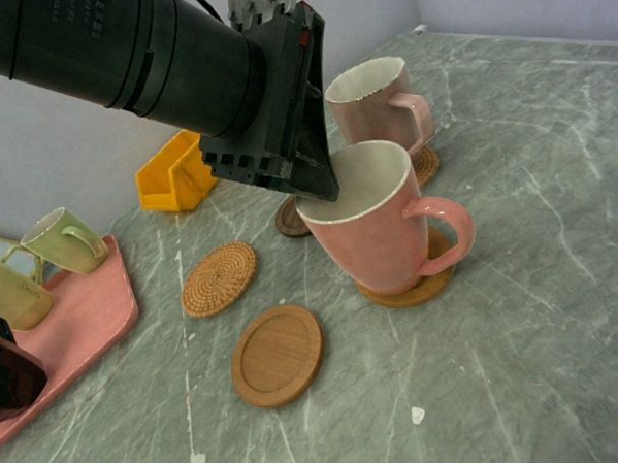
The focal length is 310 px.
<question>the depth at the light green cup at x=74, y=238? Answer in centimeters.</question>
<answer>52.0 centimeters or so.</answer>
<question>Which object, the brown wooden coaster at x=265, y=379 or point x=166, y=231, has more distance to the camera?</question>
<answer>The more distant is point x=166, y=231.</answer>
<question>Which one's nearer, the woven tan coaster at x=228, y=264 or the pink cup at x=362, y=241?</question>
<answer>Looks like the pink cup.</answer>
